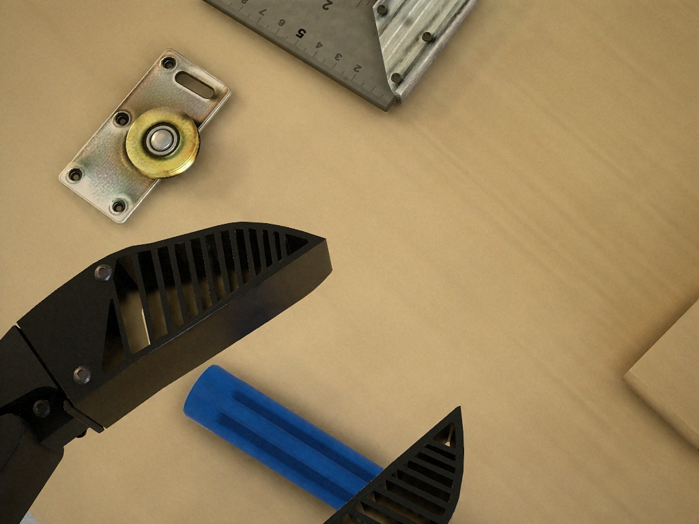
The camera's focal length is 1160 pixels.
The camera is separated from the clamp near (338, 467) by 17 in.
From the lens, the metal plate near (145, 149) is about 19 in away.
The distance from the camera to the spot at (303, 6) is 20 in.
The Euclidean distance from the clamp near (338, 467) to the spot at (697, 332) measures 6 in.
The spot at (331, 184) lies at roughly 19 in from the camera.
Relative to the camera, the spot at (639, 477) sits at a depth of 18 in.
